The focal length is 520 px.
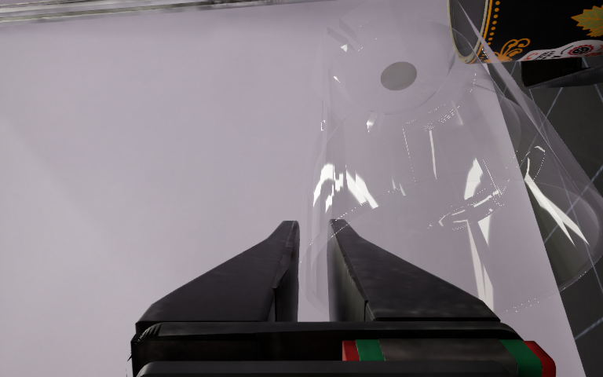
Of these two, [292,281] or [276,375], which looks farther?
[292,281]

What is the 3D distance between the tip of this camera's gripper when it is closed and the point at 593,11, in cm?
27.0

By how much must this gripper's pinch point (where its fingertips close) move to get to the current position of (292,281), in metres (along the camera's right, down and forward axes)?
(-0.006, -0.002, -0.039)

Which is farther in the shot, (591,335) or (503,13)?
(591,335)

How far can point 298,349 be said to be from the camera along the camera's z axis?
0.268ft

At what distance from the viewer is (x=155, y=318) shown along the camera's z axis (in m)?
0.082

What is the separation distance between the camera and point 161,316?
3.27 inches

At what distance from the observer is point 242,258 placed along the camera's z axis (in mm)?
115

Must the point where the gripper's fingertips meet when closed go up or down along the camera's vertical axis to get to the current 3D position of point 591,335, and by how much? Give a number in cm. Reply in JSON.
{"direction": "down", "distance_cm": 11.7}

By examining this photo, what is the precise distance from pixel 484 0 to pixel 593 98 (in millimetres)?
201

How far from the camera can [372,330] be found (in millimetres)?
81

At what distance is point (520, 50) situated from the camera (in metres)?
0.343

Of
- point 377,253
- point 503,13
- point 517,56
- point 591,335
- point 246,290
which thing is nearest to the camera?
point 246,290

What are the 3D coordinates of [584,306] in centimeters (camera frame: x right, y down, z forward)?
(27.6, 11.5, 50.4)

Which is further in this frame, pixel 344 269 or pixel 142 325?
pixel 344 269

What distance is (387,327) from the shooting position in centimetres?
7.9

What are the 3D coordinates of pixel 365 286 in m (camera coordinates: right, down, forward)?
(0.012, 0.018, 0.096)

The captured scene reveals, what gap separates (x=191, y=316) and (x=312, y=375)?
0.085ft

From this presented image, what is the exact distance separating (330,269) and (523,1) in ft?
0.822

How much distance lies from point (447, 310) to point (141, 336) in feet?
0.159

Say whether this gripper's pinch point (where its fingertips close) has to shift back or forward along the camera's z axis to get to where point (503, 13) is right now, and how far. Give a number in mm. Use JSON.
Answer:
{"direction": "forward", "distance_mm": 156}

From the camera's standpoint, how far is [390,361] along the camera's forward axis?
6.8 centimetres

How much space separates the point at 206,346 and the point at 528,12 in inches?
12.34

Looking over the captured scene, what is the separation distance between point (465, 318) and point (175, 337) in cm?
4.5

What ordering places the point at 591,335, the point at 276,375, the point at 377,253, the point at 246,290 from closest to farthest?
the point at 276,375 → the point at 246,290 → the point at 377,253 → the point at 591,335

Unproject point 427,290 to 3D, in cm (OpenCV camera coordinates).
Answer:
(2.3, 1.9, 9.4)

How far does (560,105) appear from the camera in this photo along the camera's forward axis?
52.8 cm
